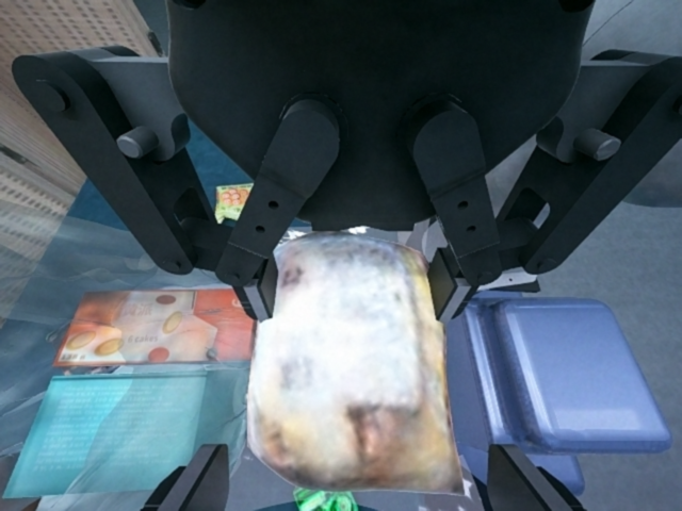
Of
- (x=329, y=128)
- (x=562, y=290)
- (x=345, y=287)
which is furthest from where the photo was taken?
(x=562, y=290)

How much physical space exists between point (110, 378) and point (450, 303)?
36.5 cm

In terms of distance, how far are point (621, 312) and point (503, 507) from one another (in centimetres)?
177.6

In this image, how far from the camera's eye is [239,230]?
0.063 meters

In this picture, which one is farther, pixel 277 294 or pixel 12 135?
pixel 12 135

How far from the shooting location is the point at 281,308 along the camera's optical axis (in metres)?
0.108

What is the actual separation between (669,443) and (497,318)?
257mm

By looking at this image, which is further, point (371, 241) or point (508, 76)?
point (371, 241)

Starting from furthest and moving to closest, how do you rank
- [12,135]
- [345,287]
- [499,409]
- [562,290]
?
[562,290] → [12,135] → [499,409] → [345,287]

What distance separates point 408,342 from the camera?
0.331 ft

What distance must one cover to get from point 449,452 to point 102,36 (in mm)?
1020

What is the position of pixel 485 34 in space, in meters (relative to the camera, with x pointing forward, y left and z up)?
(0.041, -0.025, 0.038)

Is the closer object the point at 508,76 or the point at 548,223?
the point at 508,76

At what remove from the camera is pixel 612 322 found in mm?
404

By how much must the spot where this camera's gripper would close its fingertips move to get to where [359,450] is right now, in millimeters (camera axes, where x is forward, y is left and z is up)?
(4, -1, -3)

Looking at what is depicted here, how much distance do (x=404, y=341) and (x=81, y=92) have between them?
4.58 inches

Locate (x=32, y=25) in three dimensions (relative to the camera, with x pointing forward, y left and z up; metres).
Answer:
(0.569, 0.739, 0.553)

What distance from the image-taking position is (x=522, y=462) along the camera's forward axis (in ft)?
0.224

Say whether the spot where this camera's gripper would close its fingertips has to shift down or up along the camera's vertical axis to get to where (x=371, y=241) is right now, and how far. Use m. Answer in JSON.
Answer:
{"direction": "up", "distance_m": 0.077}

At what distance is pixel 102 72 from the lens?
50mm

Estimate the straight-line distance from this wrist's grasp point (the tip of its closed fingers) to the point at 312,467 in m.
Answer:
0.019

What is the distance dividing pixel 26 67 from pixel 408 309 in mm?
123

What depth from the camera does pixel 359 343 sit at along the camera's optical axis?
99 mm

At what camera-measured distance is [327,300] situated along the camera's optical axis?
4.24 inches

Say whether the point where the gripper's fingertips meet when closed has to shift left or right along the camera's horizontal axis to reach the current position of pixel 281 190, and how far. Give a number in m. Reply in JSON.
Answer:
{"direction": "left", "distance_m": 0.019}

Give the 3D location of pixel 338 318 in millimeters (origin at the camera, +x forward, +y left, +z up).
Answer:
(104, 1, -28)

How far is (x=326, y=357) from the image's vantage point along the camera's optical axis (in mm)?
97
